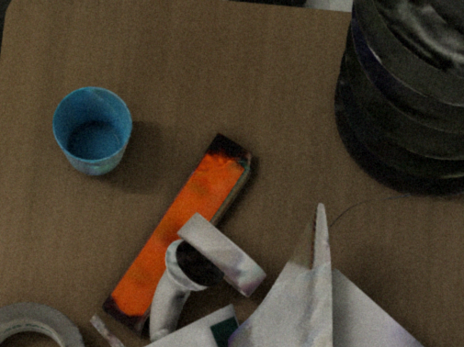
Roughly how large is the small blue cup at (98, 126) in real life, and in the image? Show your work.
Actual size ≈ 7.7 cm
Opposite edges: (62, 149), (128, 108)
Size in pixels = √((128 - 62)² + (149 - 108)²) = 78 px
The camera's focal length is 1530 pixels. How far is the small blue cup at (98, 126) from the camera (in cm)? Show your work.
Depth = focal length × actual size / size in pixels = 1530 × 7.7 / 78 = 151.0 cm
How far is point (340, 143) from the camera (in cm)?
158.8
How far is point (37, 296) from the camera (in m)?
1.543
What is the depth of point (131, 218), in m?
1.563
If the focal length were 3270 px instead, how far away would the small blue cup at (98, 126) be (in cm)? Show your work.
Depth = focal length × actual size / size in pixels = 3270 × 7.7 / 78 = 322.8 cm
